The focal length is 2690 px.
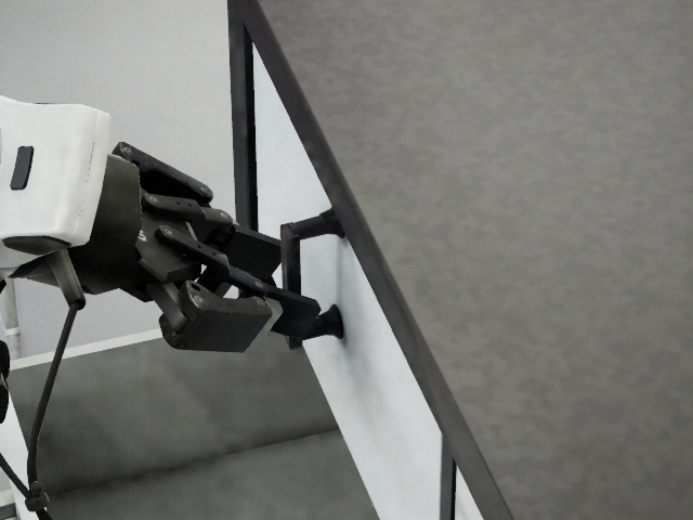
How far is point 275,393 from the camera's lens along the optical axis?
66.11 inches

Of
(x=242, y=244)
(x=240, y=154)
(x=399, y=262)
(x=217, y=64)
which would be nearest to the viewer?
(x=399, y=262)

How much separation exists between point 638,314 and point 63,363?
0.454 metres

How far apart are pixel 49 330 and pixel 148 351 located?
1.686 metres

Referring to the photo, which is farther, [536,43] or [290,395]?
[290,395]

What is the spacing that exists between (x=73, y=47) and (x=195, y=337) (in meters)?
1.740

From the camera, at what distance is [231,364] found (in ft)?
5.416

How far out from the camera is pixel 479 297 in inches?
50.51

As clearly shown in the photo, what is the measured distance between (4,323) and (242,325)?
1.960 m

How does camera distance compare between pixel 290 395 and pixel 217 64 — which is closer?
pixel 290 395

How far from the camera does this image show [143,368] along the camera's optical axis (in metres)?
1.630

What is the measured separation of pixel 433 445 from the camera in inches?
51.41

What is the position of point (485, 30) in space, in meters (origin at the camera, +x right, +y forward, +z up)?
(0.075, 1.443, 0.123)

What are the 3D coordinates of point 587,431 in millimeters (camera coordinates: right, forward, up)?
(109, 1215, -78)

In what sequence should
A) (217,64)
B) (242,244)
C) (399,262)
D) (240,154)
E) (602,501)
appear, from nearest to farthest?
(602,501), (399,262), (242,244), (240,154), (217,64)

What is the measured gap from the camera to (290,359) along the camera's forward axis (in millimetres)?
1664

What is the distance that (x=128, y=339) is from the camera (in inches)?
63.63

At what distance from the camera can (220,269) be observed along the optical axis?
1358 millimetres

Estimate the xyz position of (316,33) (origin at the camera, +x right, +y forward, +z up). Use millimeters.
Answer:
(-16, 1441, 122)

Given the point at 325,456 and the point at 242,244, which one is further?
the point at 325,456

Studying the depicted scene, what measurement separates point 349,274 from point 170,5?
1665 millimetres

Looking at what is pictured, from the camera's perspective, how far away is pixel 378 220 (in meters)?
1.325

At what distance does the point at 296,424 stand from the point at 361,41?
1.143ft
